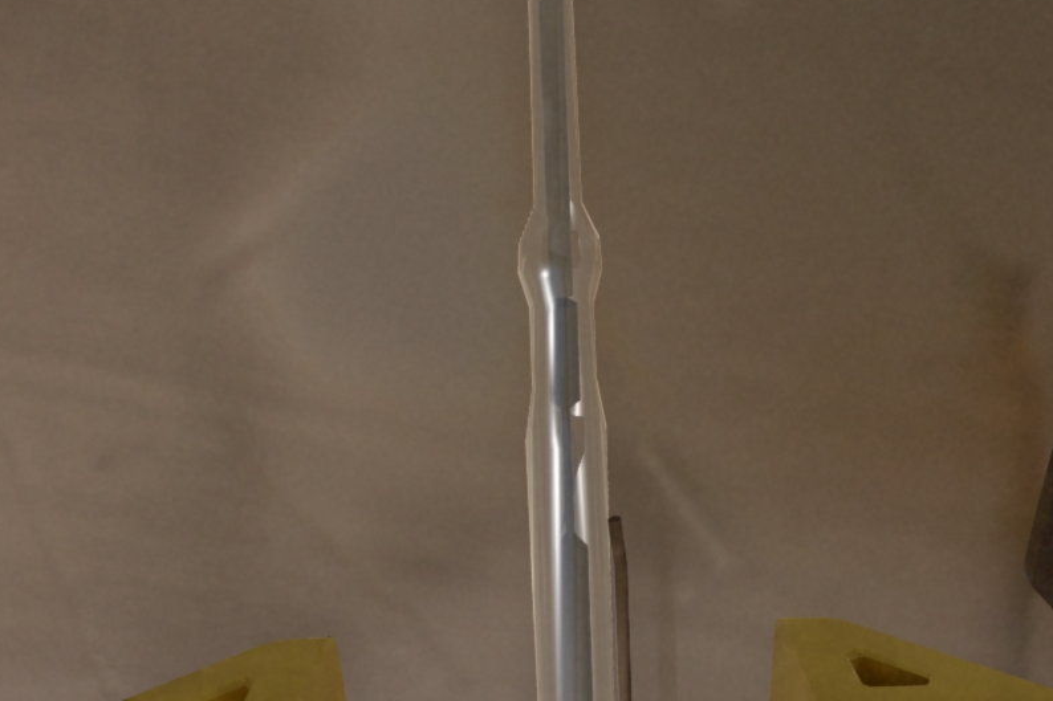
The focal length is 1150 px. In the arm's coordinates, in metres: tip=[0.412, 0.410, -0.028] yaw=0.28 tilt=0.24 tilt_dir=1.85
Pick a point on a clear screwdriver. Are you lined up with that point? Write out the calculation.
Clear screwdriver: pixel (566, 631)
Where the gripper would land: (562, 491)
Error right in the picture ≈ 0.000 m
Error up in the picture ≈ -0.017 m
Picture right, in the arm's axes = (cos(yaw), sin(yaw)) = (cos(0.28), sin(0.28)) = (0.961, 0.276)
Picture up, in the arm's axes = (-sin(yaw), cos(yaw)) = (-0.276, 0.961)
Move = error right · picture right + error up · picture up = 0.000 · (0.961, 0.276) + (-0.017) · (-0.276, 0.961) = (0.005, -0.016) m
Goal = tip + move = (0.412, 0.410) + (0.005, -0.016) = (0.417, 0.394) m
Distance to move = √(0.005² + (-0.016)²) = 0.017 m
Lined up (within 0.02 m)? 0.017 < 0.02, so yes
